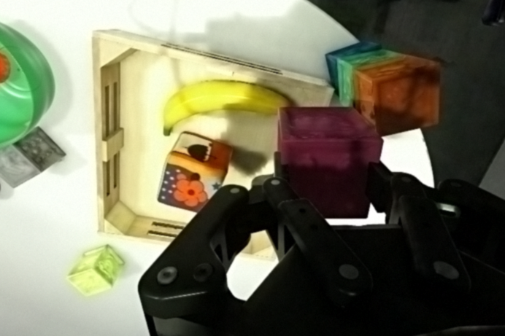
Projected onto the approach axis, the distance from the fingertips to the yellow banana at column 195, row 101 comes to 18.0 cm.
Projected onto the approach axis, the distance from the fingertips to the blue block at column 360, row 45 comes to 21.4 cm.
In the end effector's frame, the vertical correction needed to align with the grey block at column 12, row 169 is 8.8 cm down.
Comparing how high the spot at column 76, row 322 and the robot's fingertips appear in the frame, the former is lower.
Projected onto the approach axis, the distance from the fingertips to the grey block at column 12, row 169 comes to 16.8 cm.
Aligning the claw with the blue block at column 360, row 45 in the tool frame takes 8.9 cm to the right and 6.8 cm up.
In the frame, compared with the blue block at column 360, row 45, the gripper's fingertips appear lower.
